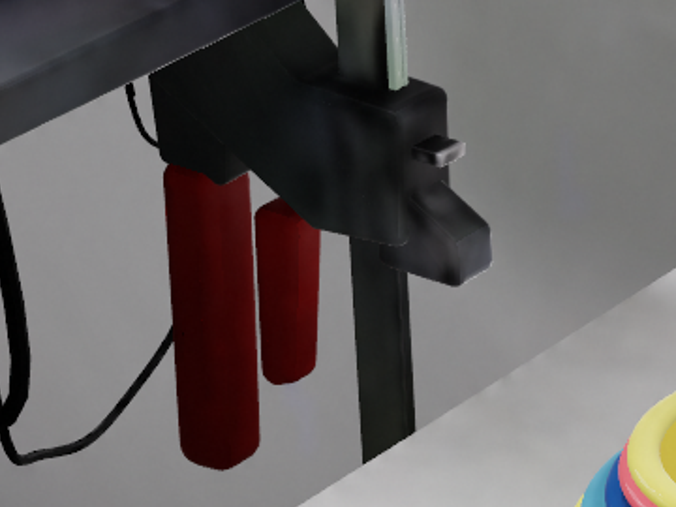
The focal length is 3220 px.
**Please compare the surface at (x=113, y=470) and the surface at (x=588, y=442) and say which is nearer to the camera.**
the surface at (x=588, y=442)

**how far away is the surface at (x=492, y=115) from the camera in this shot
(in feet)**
4.9 ft

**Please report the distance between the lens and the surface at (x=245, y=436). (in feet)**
2.7 ft

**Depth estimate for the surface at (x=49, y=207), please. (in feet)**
5.7 ft

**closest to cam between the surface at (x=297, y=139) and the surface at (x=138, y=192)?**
the surface at (x=297, y=139)

